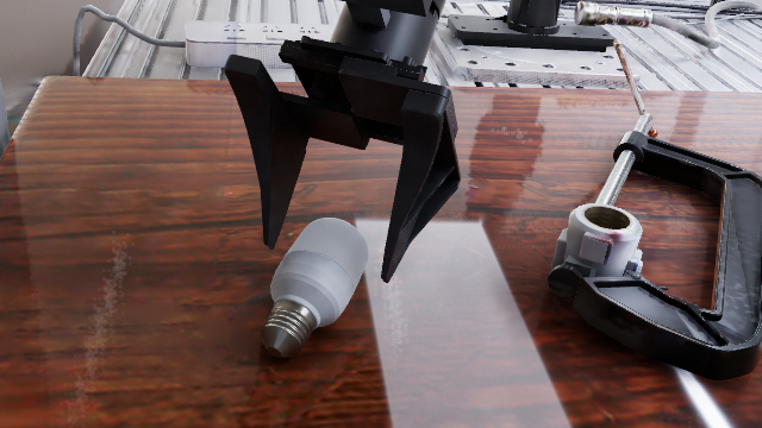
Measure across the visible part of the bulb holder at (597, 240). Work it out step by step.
Real size ≈ 5.1 cm
Edge pixels: (558, 237), (638, 243)
Apparent size = √((638 − 558)² + (243 − 237)²) = 80 px
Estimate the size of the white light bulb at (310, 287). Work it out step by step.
Real size ≈ 9.4 cm
Edge pixels: (272, 355), (348, 222)
Apparent size = √((348 − 272)² + (355 − 222)²) = 153 px
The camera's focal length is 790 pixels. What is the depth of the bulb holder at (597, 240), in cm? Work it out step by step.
Distance from the camera = focal length × real size ÷ apparent size = 790 × 5.1 ÷ 80 = 50.4 cm
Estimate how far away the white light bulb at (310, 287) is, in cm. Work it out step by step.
Distance from the camera = focal length × real size ÷ apparent size = 790 × 9.4 ÷ 153 = 48.5 cm
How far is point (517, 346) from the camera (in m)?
0.479
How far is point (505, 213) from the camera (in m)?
0.623
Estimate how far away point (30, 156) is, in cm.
63.4
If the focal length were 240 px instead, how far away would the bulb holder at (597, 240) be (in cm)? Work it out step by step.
Distance from the camera = focal length × real size ÷ apparent size = 240 × 5.1 ÷ 80 = 15.3 cm
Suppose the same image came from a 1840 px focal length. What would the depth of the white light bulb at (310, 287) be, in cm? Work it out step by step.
Distance from the camera = focal length × real size ÷ apparent size = 1840 × 9.4 ÷ 153 = 113.0 cm
